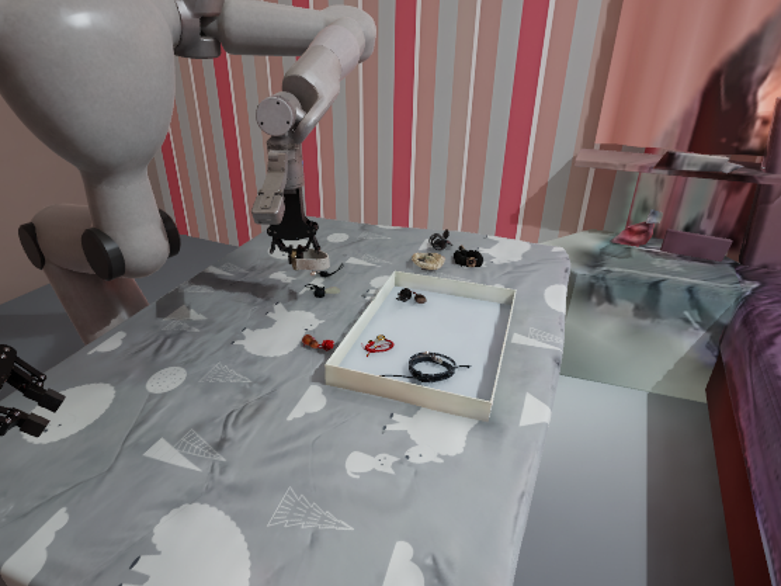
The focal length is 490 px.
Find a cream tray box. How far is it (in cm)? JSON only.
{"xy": [479, 336], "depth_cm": 83.2}
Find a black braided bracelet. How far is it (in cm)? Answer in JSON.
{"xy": [441, 377], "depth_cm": 72.6}
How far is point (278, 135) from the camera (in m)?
0.769
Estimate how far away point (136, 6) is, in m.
0.774
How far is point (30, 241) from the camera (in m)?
1.108
